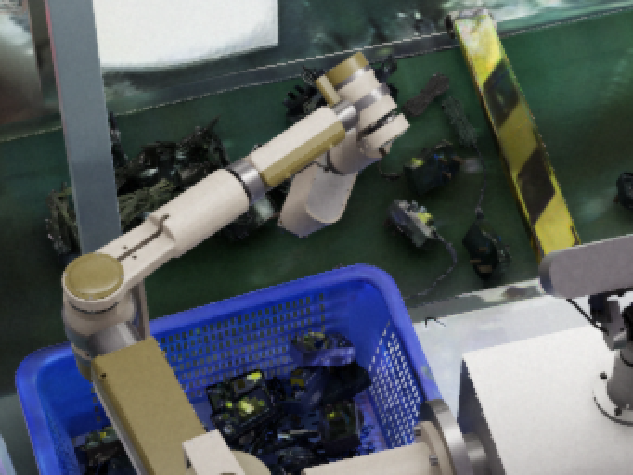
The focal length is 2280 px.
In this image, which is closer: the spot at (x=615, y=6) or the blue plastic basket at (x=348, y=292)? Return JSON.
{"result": "blue plastic basket at (x=348, y=292)"}
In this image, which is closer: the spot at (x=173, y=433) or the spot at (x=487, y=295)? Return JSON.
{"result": "spot at (x=173, y=433)"}
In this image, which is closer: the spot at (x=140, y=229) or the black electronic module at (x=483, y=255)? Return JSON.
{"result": "spot at (x=140, y=229)"}
